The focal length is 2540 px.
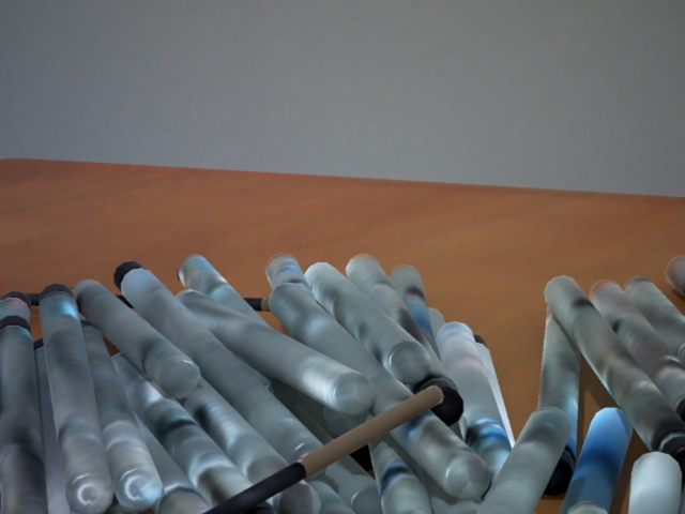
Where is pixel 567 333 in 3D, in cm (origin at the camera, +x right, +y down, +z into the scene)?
(5.6, 1.9, 63.5)

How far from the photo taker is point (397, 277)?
66.6cm

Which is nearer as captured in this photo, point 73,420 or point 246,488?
point 246,488

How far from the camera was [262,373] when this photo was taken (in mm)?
582

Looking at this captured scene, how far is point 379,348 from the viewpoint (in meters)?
0.549

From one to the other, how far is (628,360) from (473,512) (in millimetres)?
107

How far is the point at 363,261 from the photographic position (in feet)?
2.175

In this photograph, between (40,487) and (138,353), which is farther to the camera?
(138,353)

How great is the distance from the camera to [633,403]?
0.550 m

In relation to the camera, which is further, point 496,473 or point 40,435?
point 40,435

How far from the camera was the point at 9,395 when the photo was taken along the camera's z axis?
55.7 centimetres

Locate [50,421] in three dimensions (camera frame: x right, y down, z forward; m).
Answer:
(-0.063, 0.036, 0.551)

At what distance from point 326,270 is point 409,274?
0.99 inches

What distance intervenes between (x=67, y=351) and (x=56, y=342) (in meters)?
0.011

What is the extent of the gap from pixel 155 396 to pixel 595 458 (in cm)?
10.0

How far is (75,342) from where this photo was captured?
1.906 ft

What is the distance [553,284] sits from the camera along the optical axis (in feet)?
2.133
